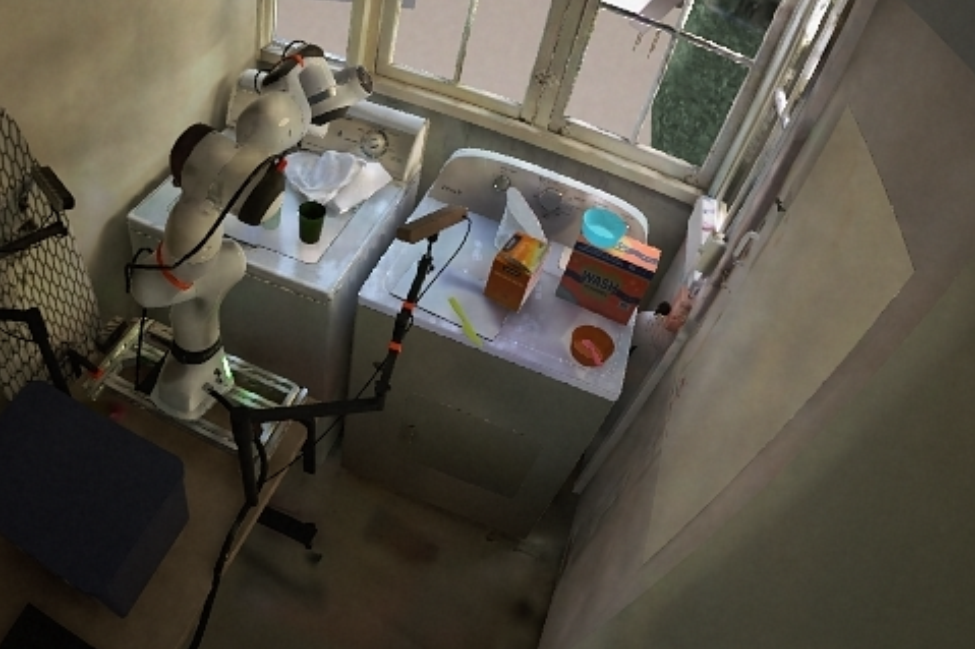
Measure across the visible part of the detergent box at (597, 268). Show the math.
True size ≈ 21.9 cm
Endpoints: (570, 257), (644, 289)
Size in pixels = sqrt((644 - 570)^2 + (289 - 257)^2) = 81 px
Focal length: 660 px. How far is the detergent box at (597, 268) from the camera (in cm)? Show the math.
Depth = focal length * true size / size in pixels = 660 * 21.9 / 81 = 178.4 cm
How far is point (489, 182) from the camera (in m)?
2.016
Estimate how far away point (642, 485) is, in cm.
169.5
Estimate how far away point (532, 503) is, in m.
2.119
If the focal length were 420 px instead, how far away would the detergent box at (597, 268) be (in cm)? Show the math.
Depth = focal length * true size / size in pixels = 420 * 21.9 / 81 = 113.6 cm
